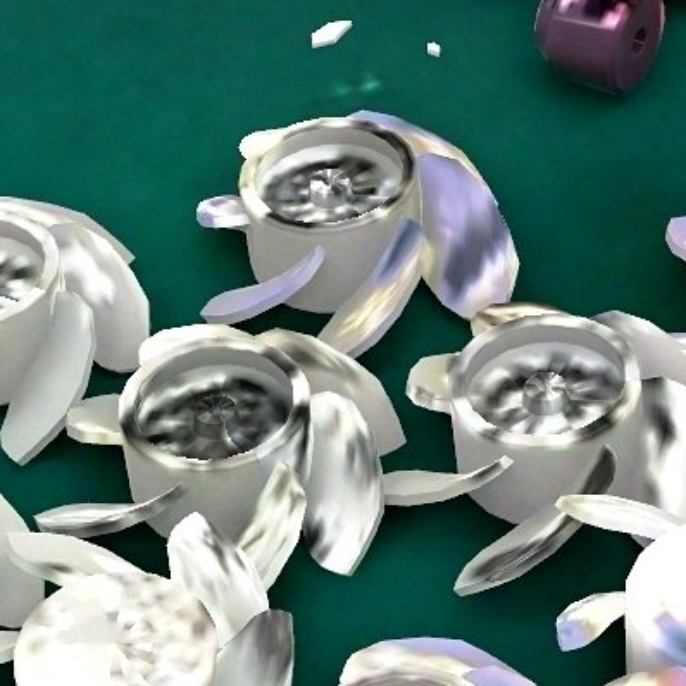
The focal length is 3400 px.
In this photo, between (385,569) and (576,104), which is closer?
(385,569)

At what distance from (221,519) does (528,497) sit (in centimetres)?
4.4

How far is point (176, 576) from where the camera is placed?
1.524 feet

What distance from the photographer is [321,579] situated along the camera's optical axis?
0.48m

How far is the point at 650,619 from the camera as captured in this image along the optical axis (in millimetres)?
450

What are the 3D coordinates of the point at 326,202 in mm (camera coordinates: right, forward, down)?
(-3, 521, -22)

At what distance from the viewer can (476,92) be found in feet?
1.84

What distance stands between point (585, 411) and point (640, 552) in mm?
22

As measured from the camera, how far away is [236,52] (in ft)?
1.88

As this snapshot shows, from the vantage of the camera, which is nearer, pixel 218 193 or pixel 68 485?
pixel 68 485

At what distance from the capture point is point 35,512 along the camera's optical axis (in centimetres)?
49.8

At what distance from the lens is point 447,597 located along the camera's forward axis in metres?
0.48

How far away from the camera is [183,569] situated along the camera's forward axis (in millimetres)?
465

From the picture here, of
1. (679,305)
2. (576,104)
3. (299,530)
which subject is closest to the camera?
(299,530)

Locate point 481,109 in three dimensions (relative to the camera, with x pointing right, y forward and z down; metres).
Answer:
(0.023, 0.558, -0.038)

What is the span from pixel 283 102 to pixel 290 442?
0.320 feet

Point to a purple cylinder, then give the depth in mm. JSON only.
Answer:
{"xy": [602, 45], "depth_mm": 546}

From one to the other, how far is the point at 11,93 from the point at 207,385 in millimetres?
95
